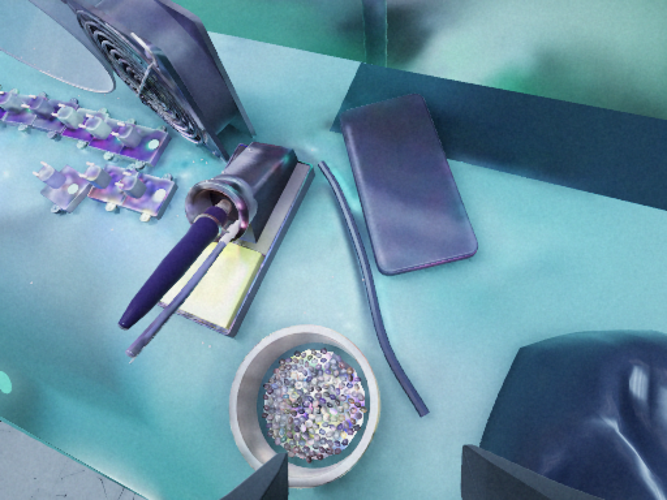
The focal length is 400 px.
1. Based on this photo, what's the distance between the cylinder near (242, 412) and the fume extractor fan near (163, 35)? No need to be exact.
About 25 centimetres.
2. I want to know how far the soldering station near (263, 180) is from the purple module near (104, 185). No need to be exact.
About 16 centimetres.
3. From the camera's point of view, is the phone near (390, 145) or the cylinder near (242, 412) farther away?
The phone.
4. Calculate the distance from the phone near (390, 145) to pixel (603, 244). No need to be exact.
About 17 centimetres.
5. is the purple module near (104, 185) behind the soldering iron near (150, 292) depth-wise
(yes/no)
Yes.
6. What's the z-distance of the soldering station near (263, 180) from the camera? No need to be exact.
About 29 centimetres.
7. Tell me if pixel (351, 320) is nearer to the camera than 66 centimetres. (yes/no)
Yes.
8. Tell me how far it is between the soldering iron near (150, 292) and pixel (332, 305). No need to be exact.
About 13 centimetres.
